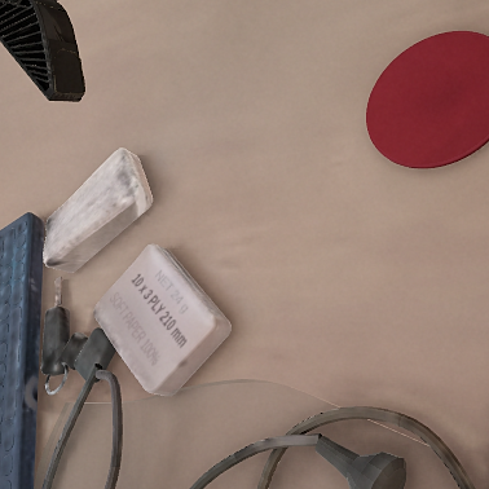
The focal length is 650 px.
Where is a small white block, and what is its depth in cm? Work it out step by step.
Pixel: (69, 236)
Edges: (45, 265), (143, 169)
Size in pixels = √((143 − 45)² + (265 − 169)²) = 137 px
Physical size ≈ 11.5 cm
Distance = focal length × physical size ÷ size in pixels = 650 × 11.5 ÷ 137 = 54.6 cm
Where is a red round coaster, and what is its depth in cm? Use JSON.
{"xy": [463, 84], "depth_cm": 38.0}
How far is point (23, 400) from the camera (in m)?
0.521
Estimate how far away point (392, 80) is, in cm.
41.4
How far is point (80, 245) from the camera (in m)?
0.536
